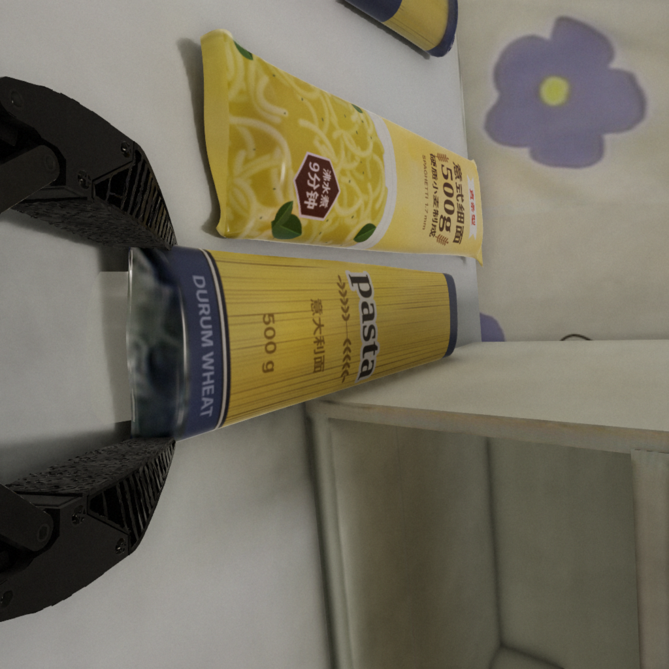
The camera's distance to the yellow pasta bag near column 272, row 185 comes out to 22 centimeters.
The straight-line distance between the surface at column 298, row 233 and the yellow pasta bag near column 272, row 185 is 3 centimeters.
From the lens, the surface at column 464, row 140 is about 46 centimeters away.
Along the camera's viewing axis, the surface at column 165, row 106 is 21 centimeters out.
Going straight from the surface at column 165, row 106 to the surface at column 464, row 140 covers 34 centimeters.
